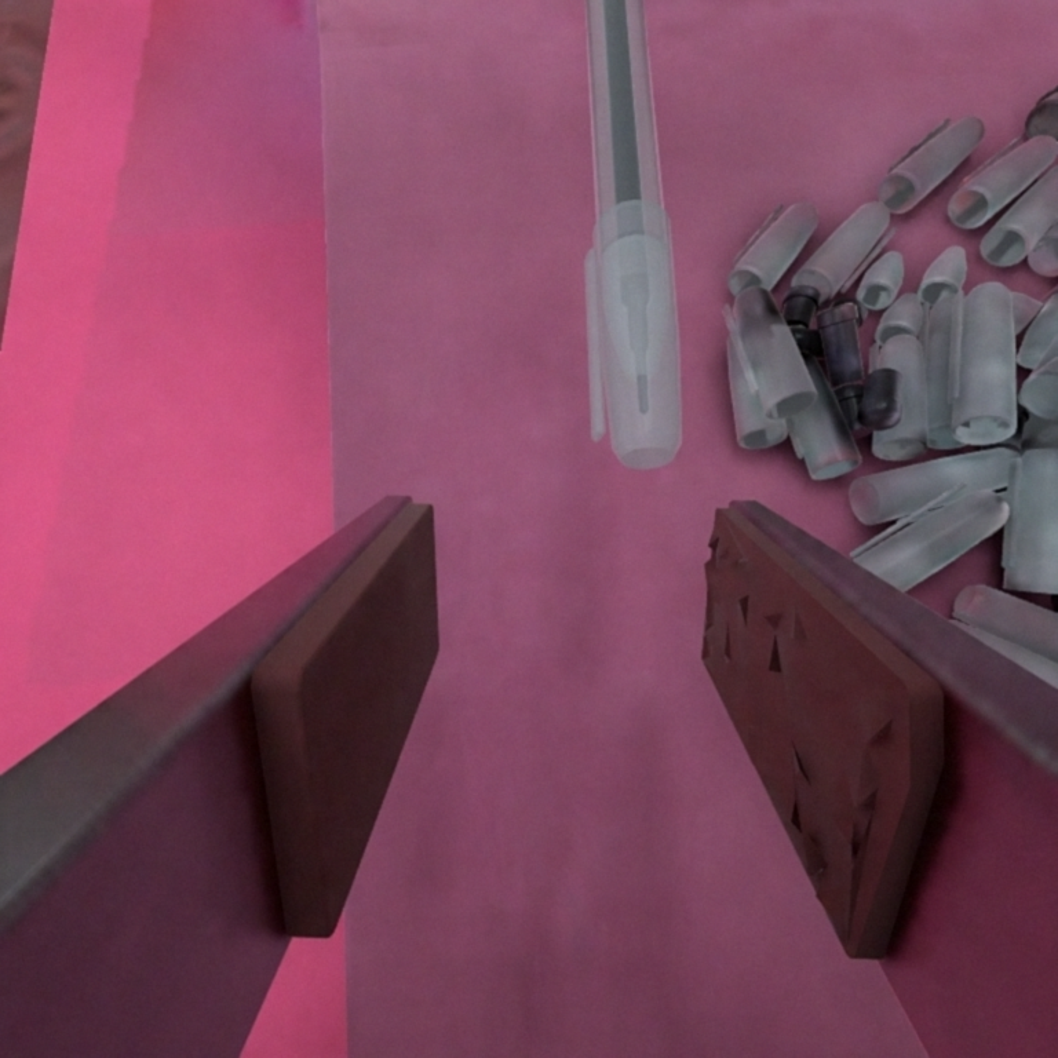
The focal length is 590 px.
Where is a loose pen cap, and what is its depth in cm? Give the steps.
Location: (788, 229)
Endpoints: (753, 234), (790, 263)
Apparent size = sqrt((790 - 753)^2 + (263 - 234)^2) = 47 px
Real size ≈ 1.2 cm
Distance from the camera = focal length * real size / apparent size = 590 * 1.2 / 47 = 15.1 cm
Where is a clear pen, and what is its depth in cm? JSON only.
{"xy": [619, 42], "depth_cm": 8.9}
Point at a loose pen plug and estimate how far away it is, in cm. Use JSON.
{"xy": [795, 296], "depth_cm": 14.6}
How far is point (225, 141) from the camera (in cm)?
18.4
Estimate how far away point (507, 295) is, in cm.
15.8
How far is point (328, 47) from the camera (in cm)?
19.0
